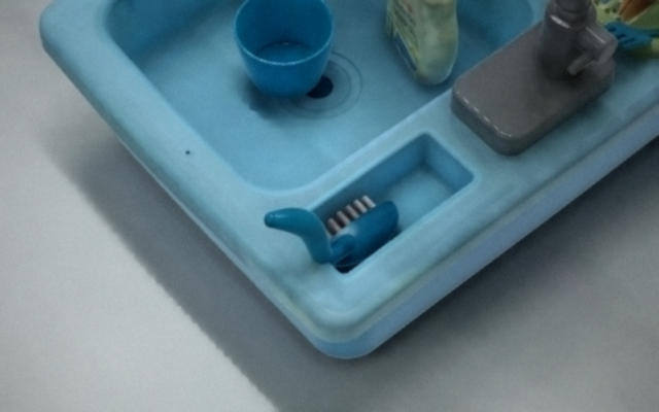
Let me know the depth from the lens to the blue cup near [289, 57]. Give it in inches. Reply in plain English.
Somewhere near 33.8 inches.
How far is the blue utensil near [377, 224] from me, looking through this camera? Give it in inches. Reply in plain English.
It's about 28.9 inches away.
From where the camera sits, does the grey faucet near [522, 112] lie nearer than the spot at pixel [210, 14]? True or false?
True
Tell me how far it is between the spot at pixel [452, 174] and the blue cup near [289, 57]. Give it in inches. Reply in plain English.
About 6.0 inches.
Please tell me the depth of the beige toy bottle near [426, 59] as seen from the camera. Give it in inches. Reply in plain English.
32.4 inches.
